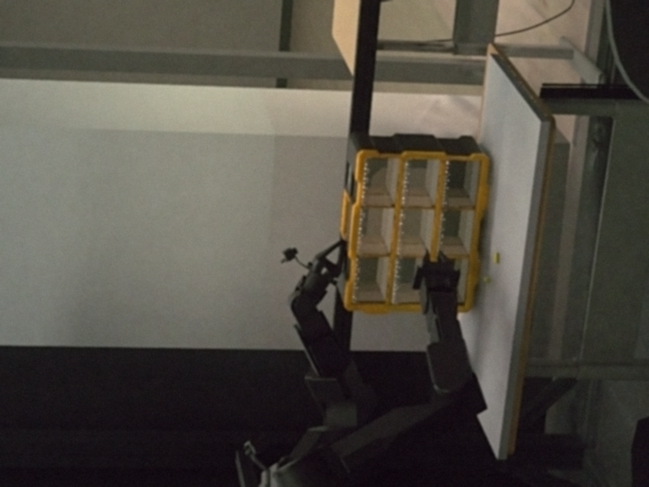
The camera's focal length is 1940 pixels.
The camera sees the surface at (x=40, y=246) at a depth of 5.94 metres.
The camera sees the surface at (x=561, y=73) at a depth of 6.22 metres.
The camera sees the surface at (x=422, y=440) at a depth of 4.03 metres.
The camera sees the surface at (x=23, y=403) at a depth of 5.57 metres.
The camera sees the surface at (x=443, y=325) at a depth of 4.22 metres.
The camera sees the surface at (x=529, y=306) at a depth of 4.22 metres.
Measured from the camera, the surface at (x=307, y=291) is 4.49 metres away.
